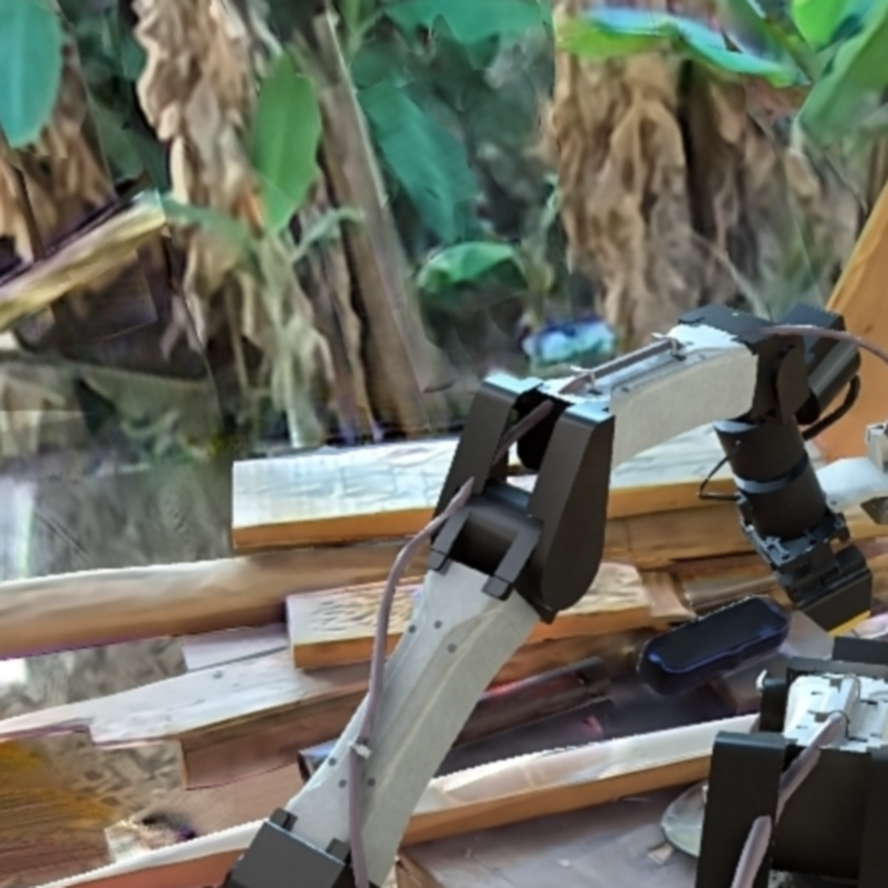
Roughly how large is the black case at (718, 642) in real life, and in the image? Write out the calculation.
Real span: about 12.7 cm
Edge pixels: (640, 676), (789, 612)
Apparent span = sqrt((789 - 640)^2 + (676 - 612)^2) = 162 px
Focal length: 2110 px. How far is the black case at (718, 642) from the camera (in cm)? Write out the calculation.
Depth = focal length * real span / apparent span = 2110 * 12.7 / 162 = 165.4 cm
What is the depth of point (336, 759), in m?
1.274
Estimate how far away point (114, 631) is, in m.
1.611
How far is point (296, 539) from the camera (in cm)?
165.0
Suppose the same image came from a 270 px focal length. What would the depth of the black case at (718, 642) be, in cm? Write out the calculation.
Depth = focal length * real span / apparent span = 270 * 12.7 / 162 = 21.2 cm
